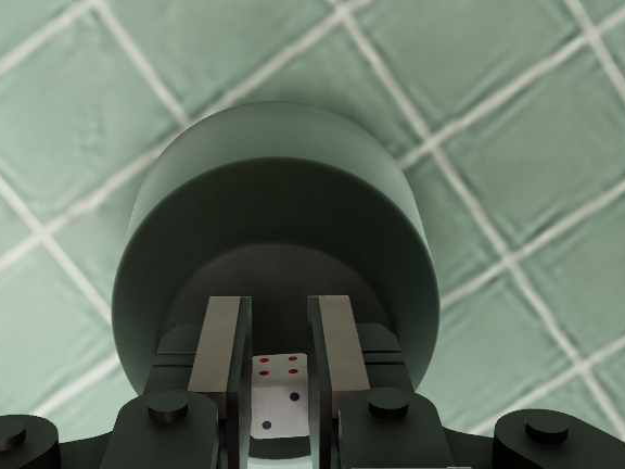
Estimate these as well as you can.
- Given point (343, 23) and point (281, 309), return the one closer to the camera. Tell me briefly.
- Going with point (281, 309).
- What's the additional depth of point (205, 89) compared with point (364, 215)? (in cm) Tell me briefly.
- About 4.8 cm further away.
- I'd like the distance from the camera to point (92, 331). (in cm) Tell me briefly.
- Somewhere near 24.6 cm.
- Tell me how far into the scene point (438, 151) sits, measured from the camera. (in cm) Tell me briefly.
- Maybe 23.5 cm.
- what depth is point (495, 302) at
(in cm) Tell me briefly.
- Maybe 24.8 cm.
